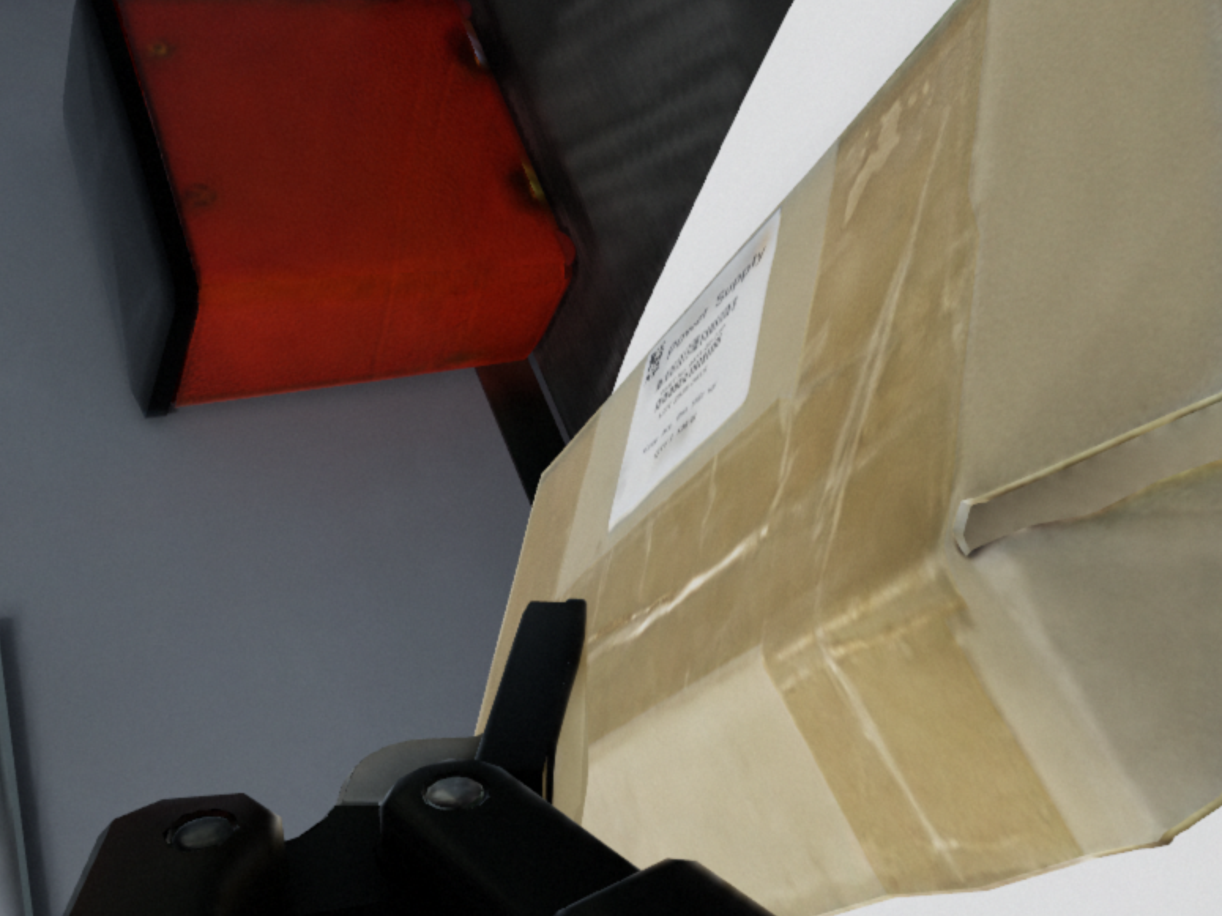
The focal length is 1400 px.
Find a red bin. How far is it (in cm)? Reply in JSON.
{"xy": [257, 141], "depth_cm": 203.7}
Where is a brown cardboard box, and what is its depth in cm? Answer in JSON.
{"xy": [931, 514], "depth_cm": 18.8}
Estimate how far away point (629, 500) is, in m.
0.332
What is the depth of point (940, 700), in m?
0.189
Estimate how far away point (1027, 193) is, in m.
0.206
